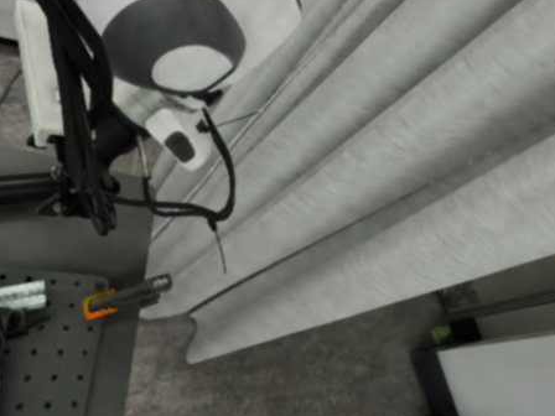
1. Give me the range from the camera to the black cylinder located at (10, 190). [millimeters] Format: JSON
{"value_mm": 431}
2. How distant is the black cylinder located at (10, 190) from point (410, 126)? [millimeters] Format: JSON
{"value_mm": 478}
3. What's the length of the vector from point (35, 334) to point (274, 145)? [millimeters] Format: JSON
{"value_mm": 382}
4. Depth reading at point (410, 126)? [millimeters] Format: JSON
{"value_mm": 402}
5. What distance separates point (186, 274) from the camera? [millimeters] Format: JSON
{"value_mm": 895}
